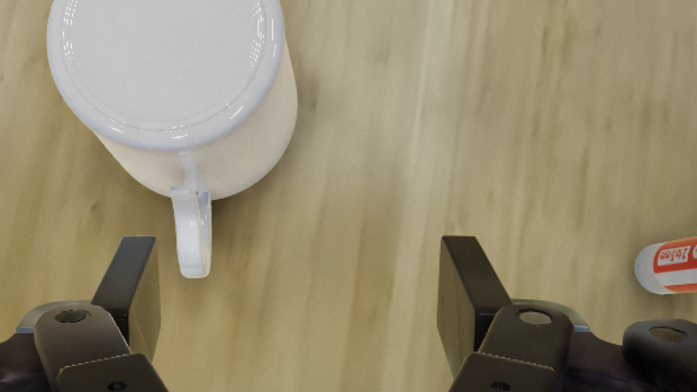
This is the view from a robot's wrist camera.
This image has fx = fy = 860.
if the hand moves 37 mm straight ahead, does it still fall short of the spot at pixel <54, 33>
yes
how far is the white cup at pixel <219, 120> in front of gripper along the direction its pointing
Measure in mm.
54 mm
How far ahead of the fingertips, along the gripper's axis, is the spot at pixel <202, 25>? Measure in mm.
65 mm
how far to strafe and how far to raise or lower to aim at the spot at pixel <202, 25>
Measure in mm.
25 mm to the left and 45 mm up
Going by the picture from the wrist, should the gripper shift up or shift down to point at the white cup?
up
